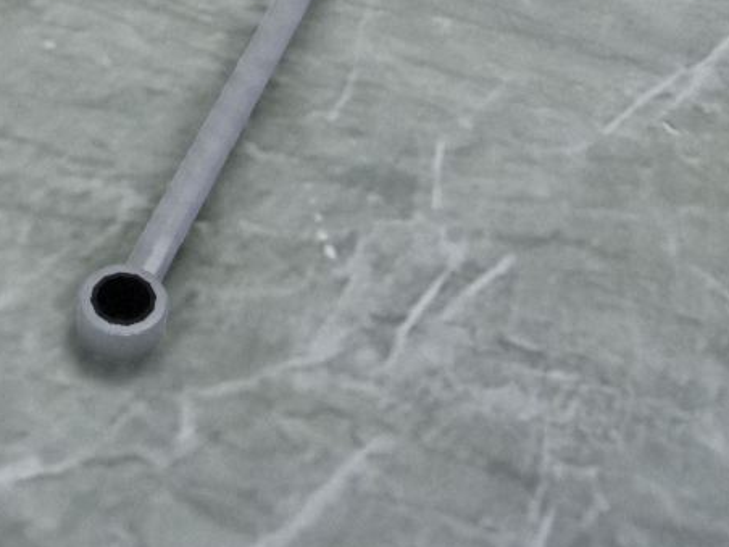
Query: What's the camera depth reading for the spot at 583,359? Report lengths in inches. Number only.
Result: 10.2
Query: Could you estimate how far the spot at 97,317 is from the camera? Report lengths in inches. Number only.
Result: 9.1
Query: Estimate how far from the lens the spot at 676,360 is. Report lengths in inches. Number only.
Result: 10.4
